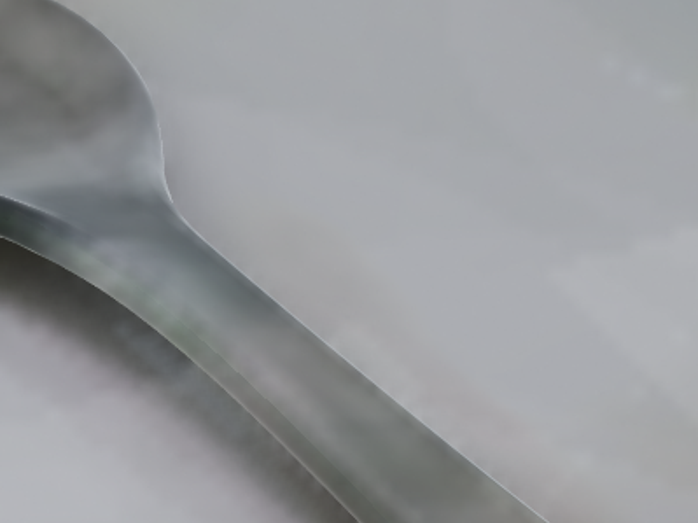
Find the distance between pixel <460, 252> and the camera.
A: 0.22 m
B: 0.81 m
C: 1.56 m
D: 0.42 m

D: 0.42 m

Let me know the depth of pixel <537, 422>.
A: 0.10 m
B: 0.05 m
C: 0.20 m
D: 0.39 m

D: 0.39 m

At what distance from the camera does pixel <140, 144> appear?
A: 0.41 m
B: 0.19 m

A: 0.41 m

